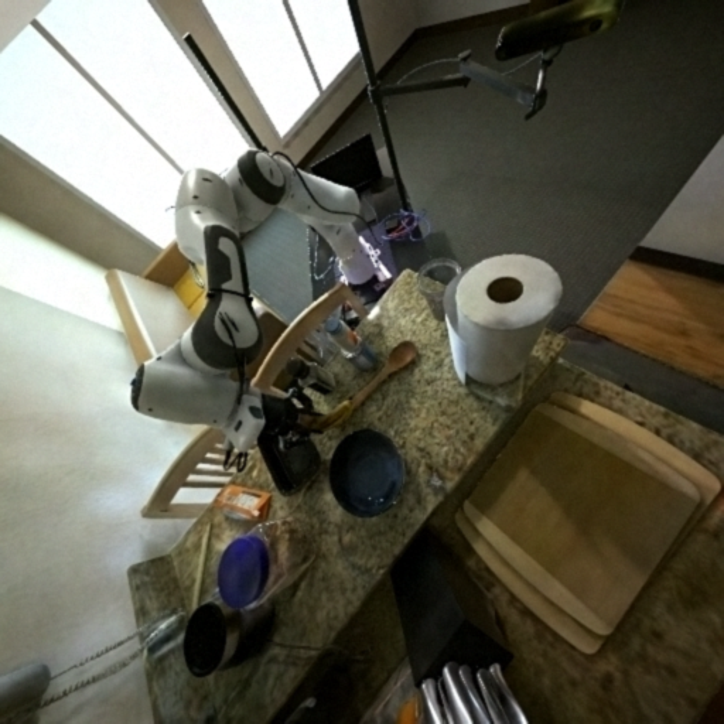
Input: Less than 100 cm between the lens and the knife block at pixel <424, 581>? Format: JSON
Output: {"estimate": true}
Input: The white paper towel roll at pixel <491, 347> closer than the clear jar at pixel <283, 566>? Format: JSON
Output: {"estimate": true}
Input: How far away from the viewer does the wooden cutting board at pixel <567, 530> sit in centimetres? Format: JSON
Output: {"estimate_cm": 51.1}
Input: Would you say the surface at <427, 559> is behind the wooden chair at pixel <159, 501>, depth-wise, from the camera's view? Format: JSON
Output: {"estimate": false}
